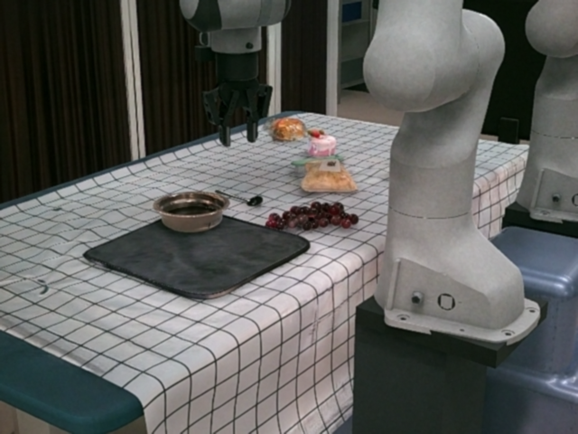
| depth separation the dark grey mat at column 206, row 265 to the bread bun at column 284, row 134 | 0.70 meters |
| the dark grey mat at column 206, row 265 / the bread bun at column 284, row 134 distance | 0.76 meters |
| depth to the pink cake at column 326, row 147 | 1.88 meters |
| the surface at column 514, row 325 depth value | 1.05 meters |
| extra depth of the surface at column 530, row 91 over the surface at column 450, row 278 | 1.59 meters |
| distance from camera to the bowl at column 179, row 212 | 1.48 meters |
| camera range to the surface at column 0, row 98 | 1.82 meters |
